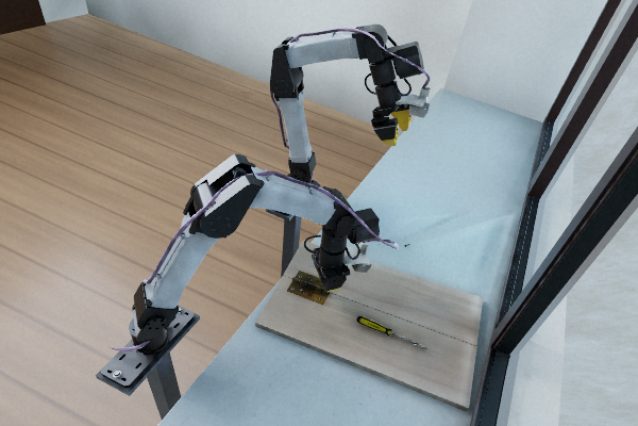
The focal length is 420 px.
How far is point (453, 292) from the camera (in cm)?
114.5
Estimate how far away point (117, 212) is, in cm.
215.9
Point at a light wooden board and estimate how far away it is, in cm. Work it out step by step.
Pixel: (448, 316)
Edge pixels: (281, 276), (476, 355)
Apparent size = sqrt((476 - 281)^2 + (355 - 276)^2) = 210 px
True size ≈ 52.0 cm
Depth = focal length * true size / apparent size = 420 * 52.0 / 210 = 104.0 cm
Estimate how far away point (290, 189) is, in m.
0.76
